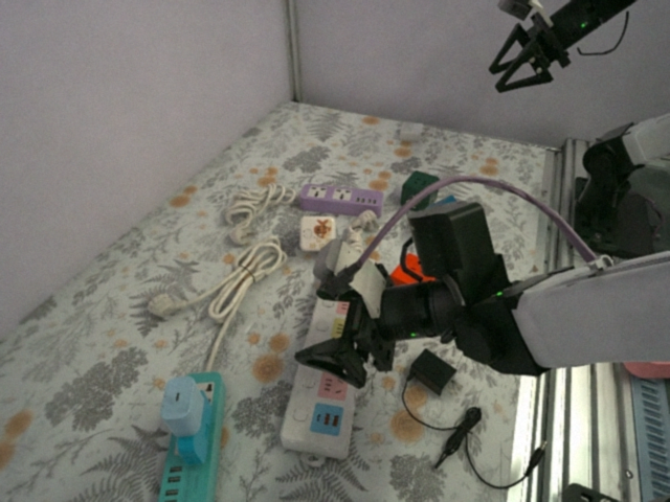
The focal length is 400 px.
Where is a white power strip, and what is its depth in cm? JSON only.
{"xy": [318, 401], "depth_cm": 48.1}
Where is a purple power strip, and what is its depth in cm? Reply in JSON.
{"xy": [335, 198], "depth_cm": 76.5}
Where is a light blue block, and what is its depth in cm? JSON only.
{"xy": [176, 402], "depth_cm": 37.9}
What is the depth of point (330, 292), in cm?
38.2
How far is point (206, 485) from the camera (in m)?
0.417
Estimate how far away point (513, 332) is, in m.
0.284
